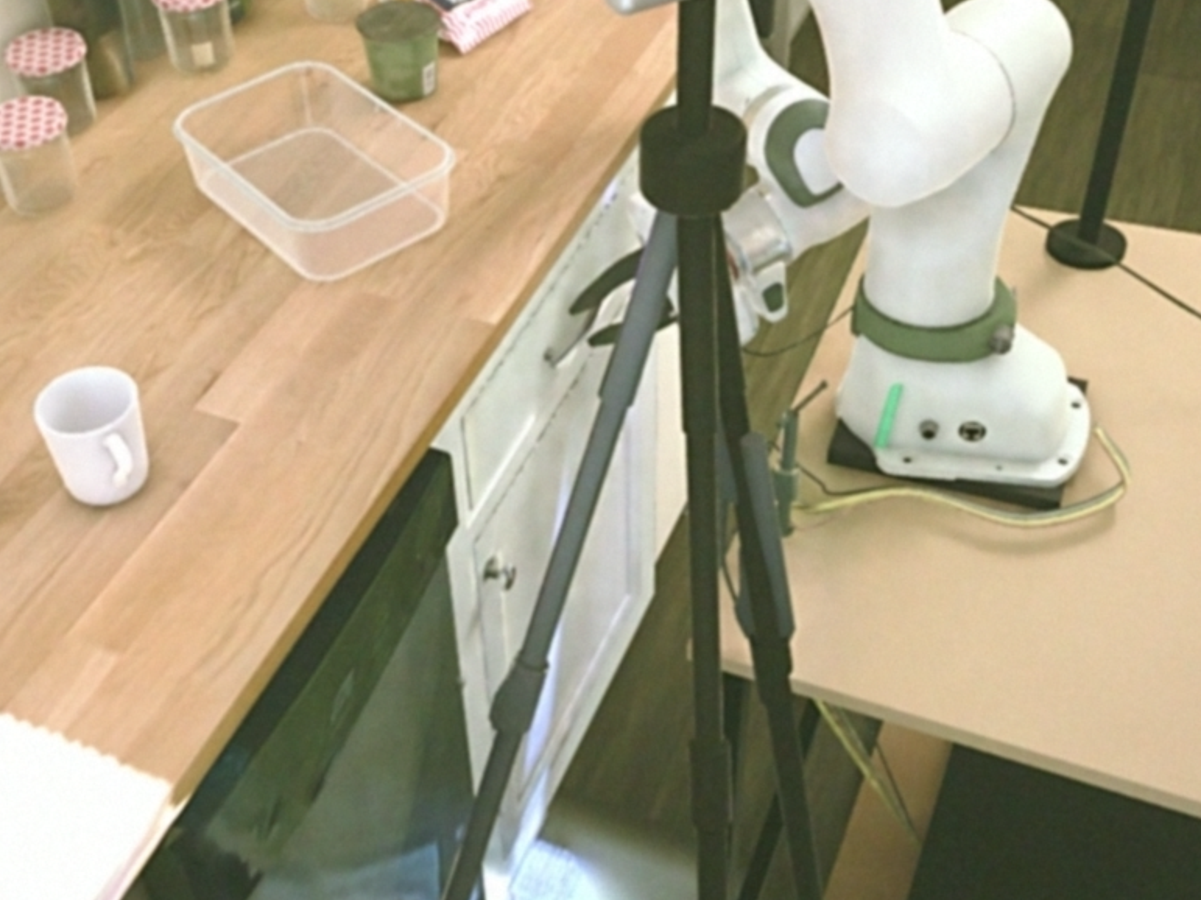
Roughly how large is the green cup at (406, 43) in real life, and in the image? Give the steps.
Real size: about 11.3 cm
Opposite edges: (394, 0), (422, 99)
Size in the image = sqrt((422 - 394)^2 + (99 - 0)^2) = 103 px
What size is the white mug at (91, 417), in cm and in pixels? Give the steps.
Real size: about 11.1 cm
Opposite edges: (70, 372), (129, 495)
Size in the image = sqrt((129 - 70)^2 + (495 - 372)^2) = 136 px
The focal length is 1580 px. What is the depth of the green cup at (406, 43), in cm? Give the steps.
Depth = focal length * real size / size in the image = 1580 * 11.3 / 103 = 173.3 cm
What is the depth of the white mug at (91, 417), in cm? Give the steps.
Depth = focal length * real size / size in the image = 1580 * 11.1 / 136 = 129.0 cm
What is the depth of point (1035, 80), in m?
1.246
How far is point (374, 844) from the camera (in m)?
1.480
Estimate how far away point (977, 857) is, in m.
1.744
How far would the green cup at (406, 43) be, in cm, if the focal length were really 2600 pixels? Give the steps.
Depth = focal length * real size / size in the image = 2600 * 11.3 / 103 = 285.2 cm
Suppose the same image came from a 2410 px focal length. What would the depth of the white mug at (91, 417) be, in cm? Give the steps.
Depth = focal length * real size / size in the image = 2410 * 11.1 / 136 = 196.7 cm
